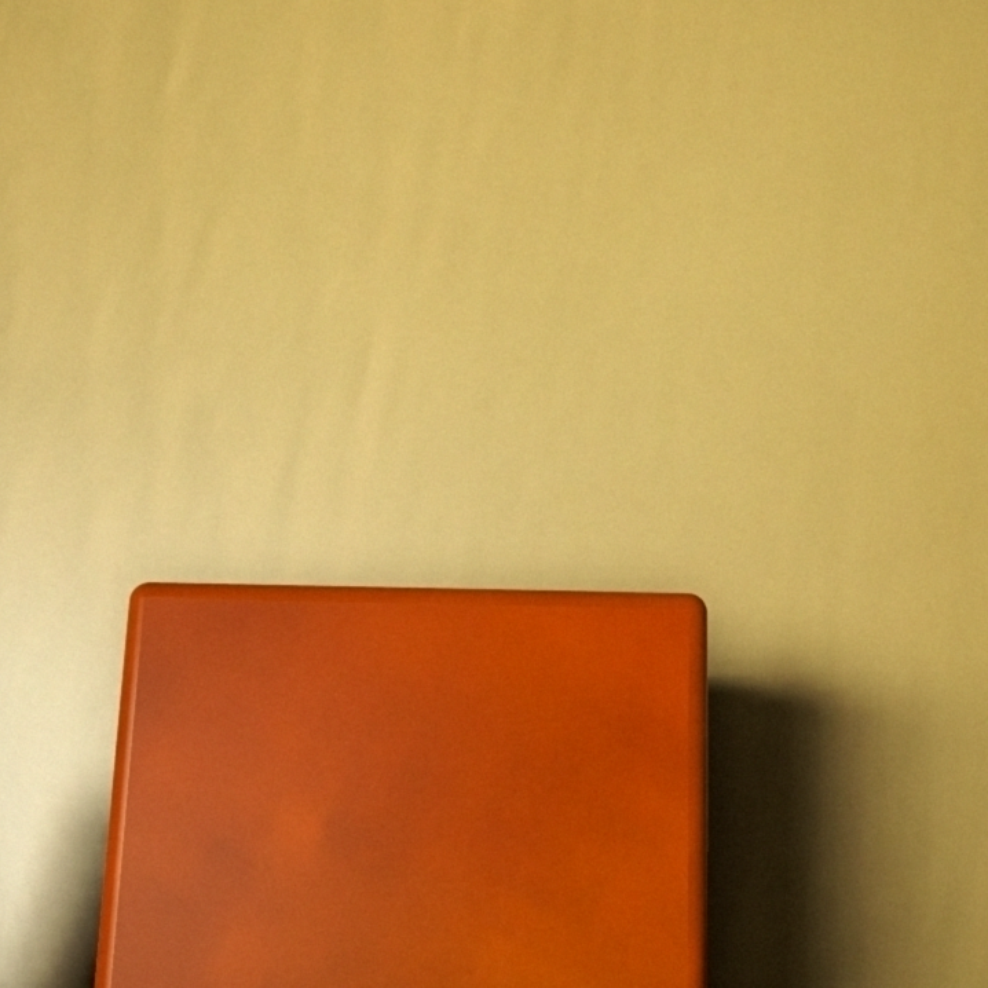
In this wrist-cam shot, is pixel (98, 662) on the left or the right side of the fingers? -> left
